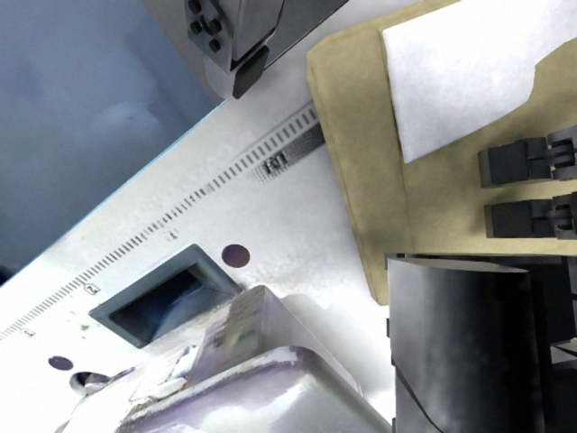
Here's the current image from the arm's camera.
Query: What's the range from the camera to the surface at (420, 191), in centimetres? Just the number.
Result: 16
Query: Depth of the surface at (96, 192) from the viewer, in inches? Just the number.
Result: 36
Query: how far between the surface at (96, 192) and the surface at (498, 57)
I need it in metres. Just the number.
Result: 1.18
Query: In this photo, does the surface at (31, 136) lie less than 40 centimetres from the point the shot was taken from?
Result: No
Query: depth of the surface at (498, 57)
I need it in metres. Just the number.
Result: 0.12
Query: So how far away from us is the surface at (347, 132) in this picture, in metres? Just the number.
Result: 0.14
